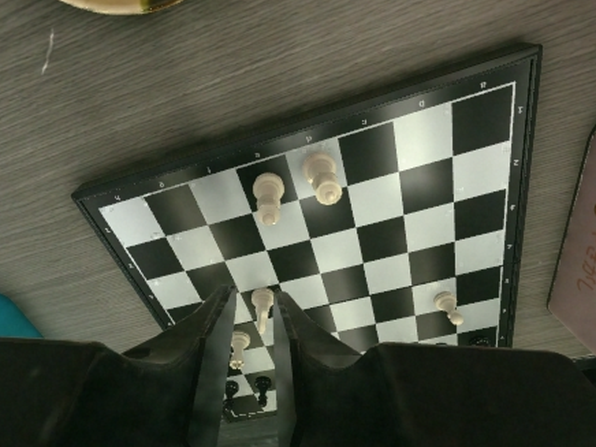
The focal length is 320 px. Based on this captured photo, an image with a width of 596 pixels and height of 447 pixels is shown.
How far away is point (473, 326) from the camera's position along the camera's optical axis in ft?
0.915

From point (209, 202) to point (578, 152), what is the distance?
0.241 metres

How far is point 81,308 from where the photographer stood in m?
0.260

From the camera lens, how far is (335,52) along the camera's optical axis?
18.2 centimetres

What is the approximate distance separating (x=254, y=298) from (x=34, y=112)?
0.620ft

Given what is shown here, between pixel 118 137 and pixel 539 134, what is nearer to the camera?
pixel 118 137

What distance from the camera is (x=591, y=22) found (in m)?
0.189

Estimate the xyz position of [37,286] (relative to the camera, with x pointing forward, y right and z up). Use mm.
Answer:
(245, -221, -53)

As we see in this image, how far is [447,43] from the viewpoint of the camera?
186 mm

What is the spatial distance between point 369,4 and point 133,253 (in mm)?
212

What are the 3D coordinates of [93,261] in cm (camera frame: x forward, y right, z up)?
(23.7, -16.5, -3.0)

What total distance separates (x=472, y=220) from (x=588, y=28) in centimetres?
11.7

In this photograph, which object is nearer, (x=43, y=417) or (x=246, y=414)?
(x=43, y=417)

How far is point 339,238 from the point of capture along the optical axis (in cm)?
22.4

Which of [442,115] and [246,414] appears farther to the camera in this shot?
[246,414]

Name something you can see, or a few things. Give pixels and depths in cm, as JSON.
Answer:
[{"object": "white chess pawn", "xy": [446, 302], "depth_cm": 25.1}]

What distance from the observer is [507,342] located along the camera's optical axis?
0.958 feet

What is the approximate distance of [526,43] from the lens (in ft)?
0.601
